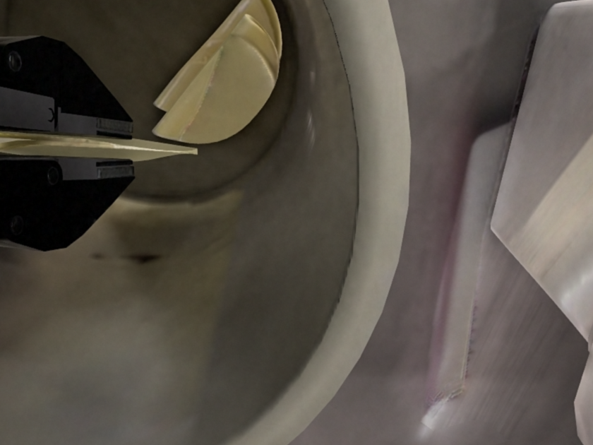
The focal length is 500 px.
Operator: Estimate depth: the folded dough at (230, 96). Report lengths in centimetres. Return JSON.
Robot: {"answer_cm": 27.5}
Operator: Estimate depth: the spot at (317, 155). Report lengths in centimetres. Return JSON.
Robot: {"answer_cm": 20.3}
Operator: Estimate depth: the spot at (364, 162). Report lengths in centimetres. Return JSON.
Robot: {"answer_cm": 9.6}
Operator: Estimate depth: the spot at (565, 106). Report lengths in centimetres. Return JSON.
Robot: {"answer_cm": 23.7}
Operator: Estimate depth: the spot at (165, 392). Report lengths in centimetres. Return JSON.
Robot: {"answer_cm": 17.1}
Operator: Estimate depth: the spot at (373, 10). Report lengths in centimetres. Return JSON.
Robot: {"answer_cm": 8.4}
